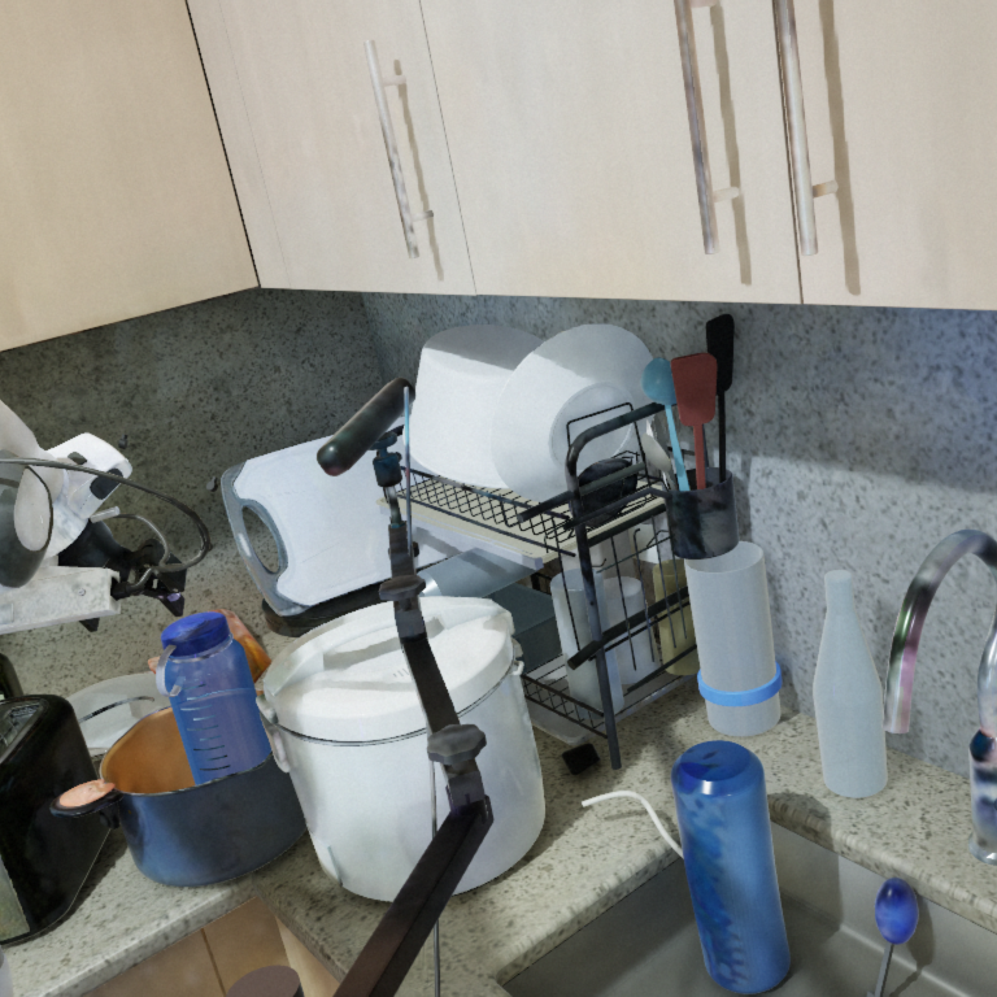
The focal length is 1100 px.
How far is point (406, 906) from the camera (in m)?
0.598
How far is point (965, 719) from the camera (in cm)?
116.9
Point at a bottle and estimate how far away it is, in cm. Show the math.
Position in the image: (853, 730)
Edges: (812, 686), (879, 681)
Apparent size = √((879 - 812)² + (686 - 681)²) = 67 px
Real size ≈ 6.9 cm
Depth = focal length × real size / apparent size = 1100 × 6.9 / 67 = 113.3 cm
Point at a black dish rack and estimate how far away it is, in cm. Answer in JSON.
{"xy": [549, 704], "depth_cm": 144.2}
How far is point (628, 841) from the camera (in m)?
1.190
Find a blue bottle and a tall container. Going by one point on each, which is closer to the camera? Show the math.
Blue bottle: at (732, 827), depth ≈ 105.7 cm
Tall container: at (740, 628), depth ≈ 128.6 cm
Comparison: 105.7 < 128.6
Answer: blue bottle
